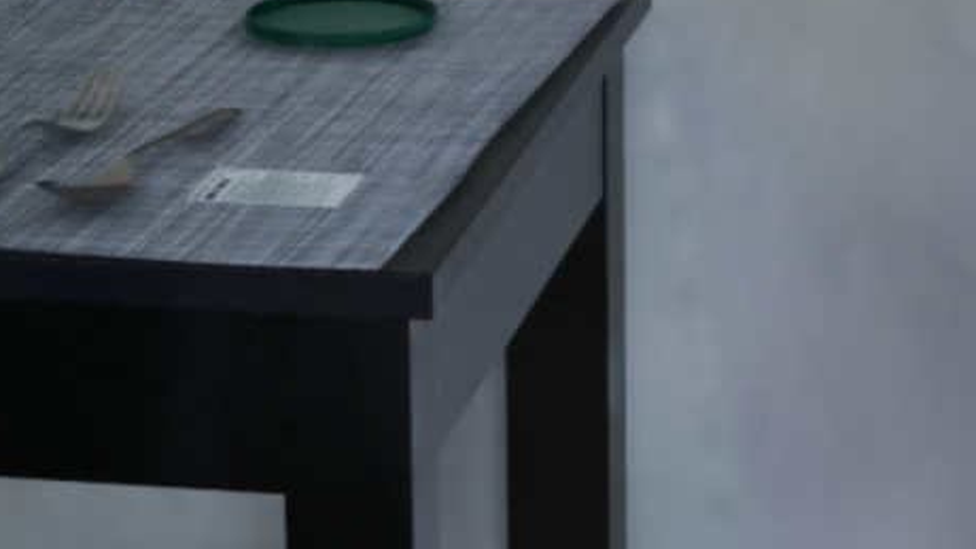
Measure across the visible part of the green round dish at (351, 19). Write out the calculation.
Physical span ≈ 8.7 cm
Edge pixels: (244, 19), (436, 19)
Span in pixels = 436 − 244 = 192 px
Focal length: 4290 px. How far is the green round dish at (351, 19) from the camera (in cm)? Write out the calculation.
Depth = focal length × physical span / span in pixels = 4290 × 8.7 / 192 = 194.4 cm
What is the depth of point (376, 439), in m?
1.607
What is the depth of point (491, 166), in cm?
171.7
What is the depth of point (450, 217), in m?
1.647
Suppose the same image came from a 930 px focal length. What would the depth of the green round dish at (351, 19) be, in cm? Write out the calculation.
Depth = focal length × physical span / span in pixels = 930 × 8.7 / 192 = 42.1 cm
